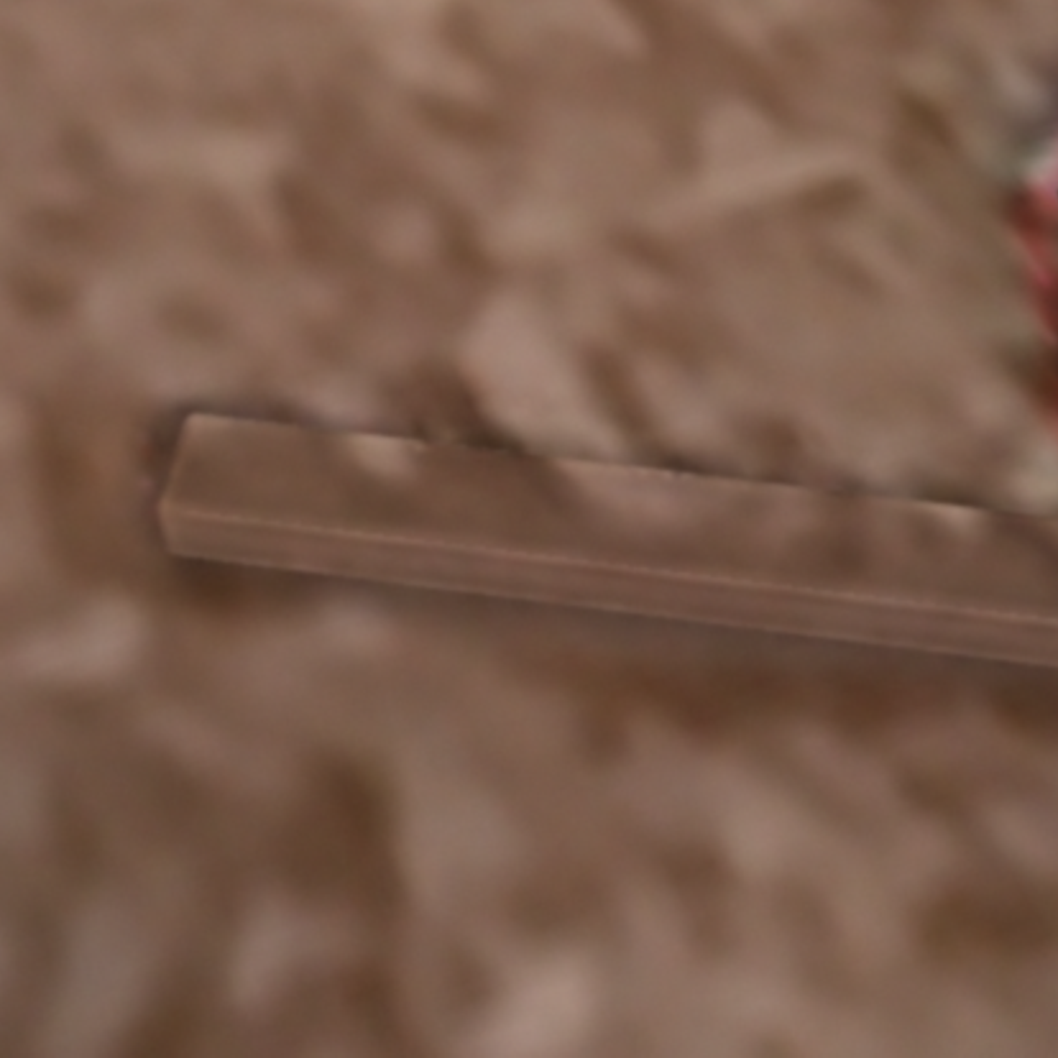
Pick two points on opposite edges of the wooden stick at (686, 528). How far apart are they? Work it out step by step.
True size ~ 1.0 cm
Endpoints: (675, 618), (693, 473)
Apparent size = sqrt((693 - 675)**2 + (618 - 473)**2) = 146 px
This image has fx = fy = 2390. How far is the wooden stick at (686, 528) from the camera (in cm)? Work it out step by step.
Distance = focal length * true size / apparent size = 2390 * 1.0 / 146 = 16.4 cm
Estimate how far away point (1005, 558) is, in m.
0.16
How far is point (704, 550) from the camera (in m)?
0.16
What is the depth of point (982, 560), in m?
0.16
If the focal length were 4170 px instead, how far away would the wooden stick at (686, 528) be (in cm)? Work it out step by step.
Distance = focal length * true size / apparent size = 4170 * 1.0 / 146 = 28.6 cm
